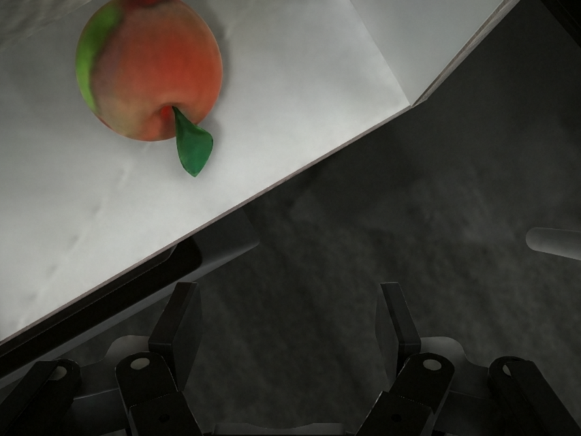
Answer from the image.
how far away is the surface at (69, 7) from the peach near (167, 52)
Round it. 0.23 m
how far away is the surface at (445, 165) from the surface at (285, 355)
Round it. 0.37 m
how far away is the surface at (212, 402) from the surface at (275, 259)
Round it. 0.23 m
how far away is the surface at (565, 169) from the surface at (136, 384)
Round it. 0.83 m
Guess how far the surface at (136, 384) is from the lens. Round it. 0.15 m
